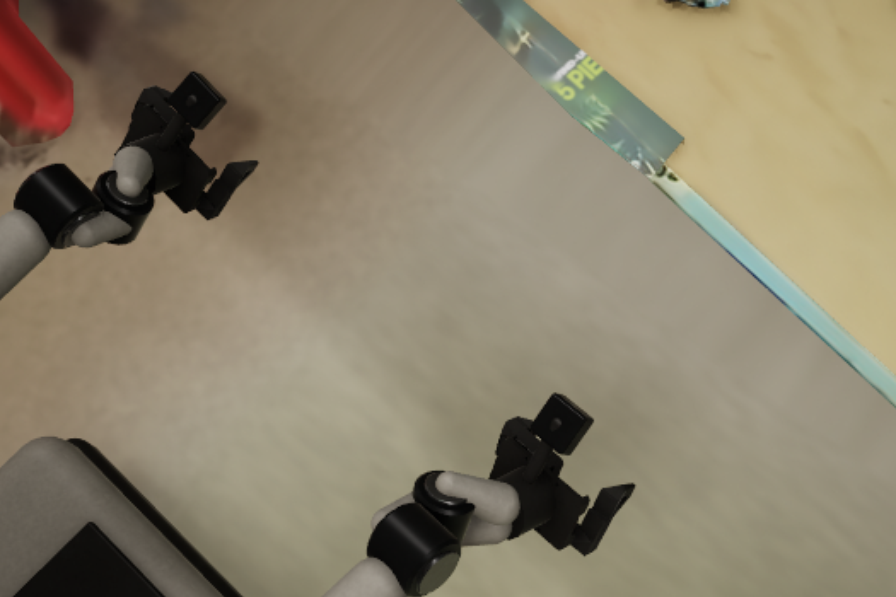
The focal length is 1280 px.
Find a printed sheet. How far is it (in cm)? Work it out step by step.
Pixel: (649, 152)
Endpoints: (549, 94), (585, 53)
Span in the image = √((585 − 549)² + (94 − 53)²) = 55 px
Physical span ≈ 4.0 cm
Distance = focal length × physical span / span in the image = 1280 × 4.0 / 55 = 93.1 cm
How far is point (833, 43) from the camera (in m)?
0.89
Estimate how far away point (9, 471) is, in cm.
142.8
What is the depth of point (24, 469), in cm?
142.5
